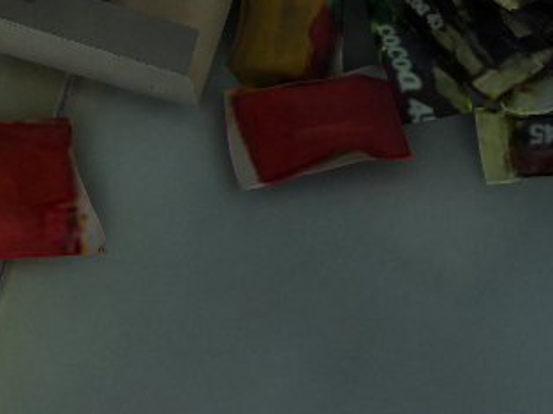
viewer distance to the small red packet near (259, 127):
41.9 in.
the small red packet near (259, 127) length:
2.3 in.
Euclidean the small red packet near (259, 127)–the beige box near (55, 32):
4.0 in.
